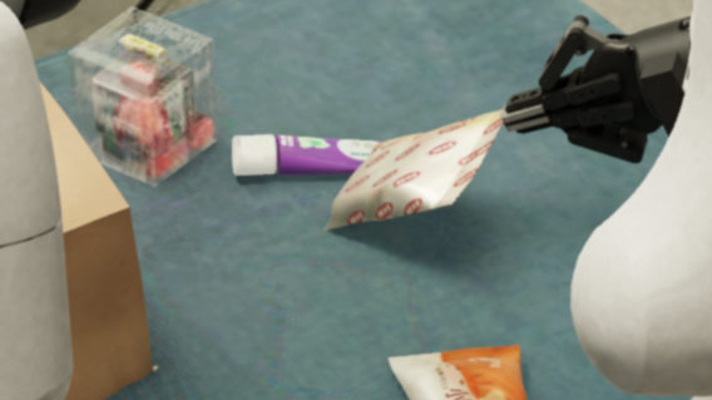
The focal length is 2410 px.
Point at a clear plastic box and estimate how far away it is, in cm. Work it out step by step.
Location: (136, 68)
Edge pixels: (102, 26), (195, 156)
Span in the image = sqrt((195 - 102)**2 + (156 - 26)**2) = 160 px
Actual span ~ 13.0 cm
Depth = focal length * actual span / span in the image = 2410 * 13.0 / 160 = 195.8 cm
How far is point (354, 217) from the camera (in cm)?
188.5
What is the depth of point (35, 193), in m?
1.023
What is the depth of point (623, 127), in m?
1.827
